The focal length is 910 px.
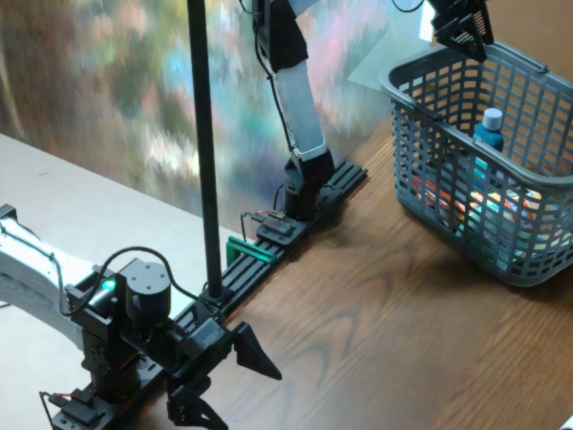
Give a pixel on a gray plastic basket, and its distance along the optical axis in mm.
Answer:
(453, 178), 1537 mm

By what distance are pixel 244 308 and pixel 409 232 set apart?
36.1 cm

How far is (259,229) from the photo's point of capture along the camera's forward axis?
5.368 ft

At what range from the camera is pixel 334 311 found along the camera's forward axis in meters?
1.523

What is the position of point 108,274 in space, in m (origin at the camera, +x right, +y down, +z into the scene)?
(-0.241, 0.081, 1.255)

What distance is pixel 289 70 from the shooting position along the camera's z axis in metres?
1.452

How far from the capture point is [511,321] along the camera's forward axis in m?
1.508

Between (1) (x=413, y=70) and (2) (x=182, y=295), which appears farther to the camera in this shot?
(2) (x=182, y=295)

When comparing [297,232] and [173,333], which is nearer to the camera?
[173,333]

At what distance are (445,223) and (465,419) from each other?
42.4 cm

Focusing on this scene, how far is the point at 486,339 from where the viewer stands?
147.5 centimetres

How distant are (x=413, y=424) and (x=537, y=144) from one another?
63.4 centimetres

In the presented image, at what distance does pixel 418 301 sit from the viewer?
154.4cm

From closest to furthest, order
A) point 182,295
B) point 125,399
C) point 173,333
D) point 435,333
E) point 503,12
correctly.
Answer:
point 173,333 < point 125,399 < point 435,333 < point 503,12 < point 182,295

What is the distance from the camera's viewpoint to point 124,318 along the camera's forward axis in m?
1.209

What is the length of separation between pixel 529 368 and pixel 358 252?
0.378 metres

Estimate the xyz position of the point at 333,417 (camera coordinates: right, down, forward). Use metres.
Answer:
(0.070, 0.300, 1.350)

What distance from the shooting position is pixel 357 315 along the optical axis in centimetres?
151.6
